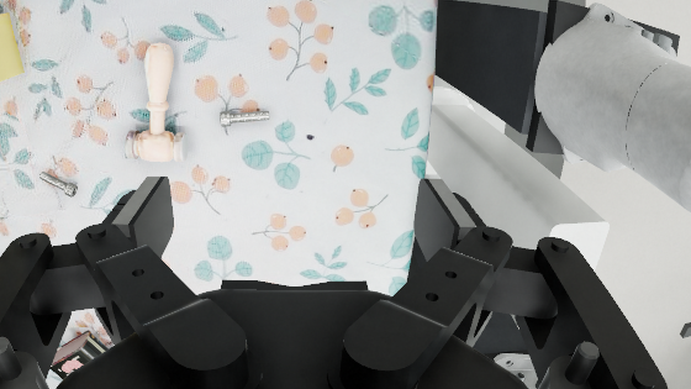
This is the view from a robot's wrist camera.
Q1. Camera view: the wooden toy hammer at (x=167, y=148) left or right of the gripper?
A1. Left!

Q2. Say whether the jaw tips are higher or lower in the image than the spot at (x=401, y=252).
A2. In the image, the jaw tips appear higher than the spot at (x=401, y=252).

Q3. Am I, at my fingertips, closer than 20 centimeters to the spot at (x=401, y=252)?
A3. no

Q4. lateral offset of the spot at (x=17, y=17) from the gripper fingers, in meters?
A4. Just about 0.300 meters left.

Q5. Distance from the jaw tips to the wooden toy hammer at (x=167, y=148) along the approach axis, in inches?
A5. That'd be 10.6 inches.

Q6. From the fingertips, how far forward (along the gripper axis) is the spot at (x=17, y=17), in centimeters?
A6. 29.3 centimeters forward.

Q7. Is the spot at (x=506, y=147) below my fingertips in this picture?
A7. No.

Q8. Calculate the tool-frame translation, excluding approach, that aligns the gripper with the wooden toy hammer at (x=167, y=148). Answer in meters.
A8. Go 0.127 meters left and 0.074 meters down.

